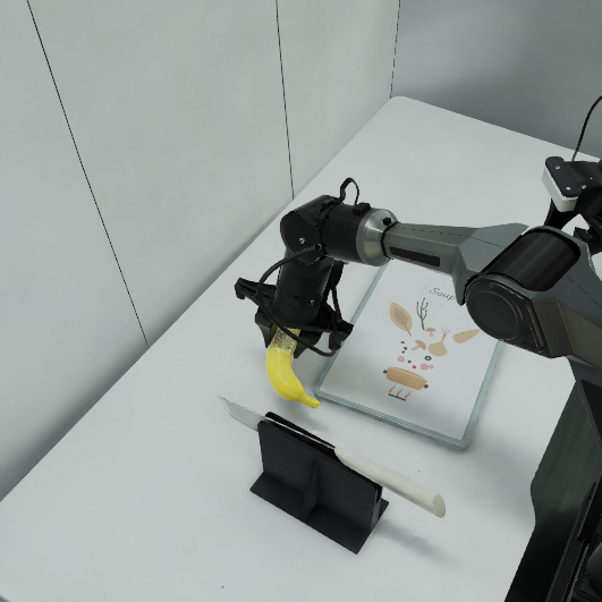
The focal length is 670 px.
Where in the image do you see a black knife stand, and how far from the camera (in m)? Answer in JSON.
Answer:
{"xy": [302, 474], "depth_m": 0.780}

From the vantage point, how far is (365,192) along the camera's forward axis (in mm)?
1241

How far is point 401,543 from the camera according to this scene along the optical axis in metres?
0.775

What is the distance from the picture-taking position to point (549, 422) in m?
0.889

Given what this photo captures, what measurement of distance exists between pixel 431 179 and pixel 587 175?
428 millimetres

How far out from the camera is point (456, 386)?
921mm

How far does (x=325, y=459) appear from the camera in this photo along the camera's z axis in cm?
72.0

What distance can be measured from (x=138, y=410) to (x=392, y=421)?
0.348 metres

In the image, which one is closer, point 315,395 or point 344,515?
point 344,515

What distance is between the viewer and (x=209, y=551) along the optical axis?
776 mm

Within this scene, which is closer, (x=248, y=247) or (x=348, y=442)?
(x=348, y=442)

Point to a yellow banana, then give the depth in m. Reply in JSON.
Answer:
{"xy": [289, 384], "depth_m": 0.844}

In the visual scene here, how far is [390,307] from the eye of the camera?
1.026m

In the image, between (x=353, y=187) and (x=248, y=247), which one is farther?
(x=353, y=187)

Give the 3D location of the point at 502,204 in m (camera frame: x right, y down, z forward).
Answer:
(0.366, -0.173, 1.212)

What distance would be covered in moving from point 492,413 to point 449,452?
0.093m

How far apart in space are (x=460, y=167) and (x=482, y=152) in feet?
0.225

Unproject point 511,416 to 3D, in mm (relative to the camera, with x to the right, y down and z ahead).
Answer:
(292, 160, 897)

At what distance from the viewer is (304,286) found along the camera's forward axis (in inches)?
30.25
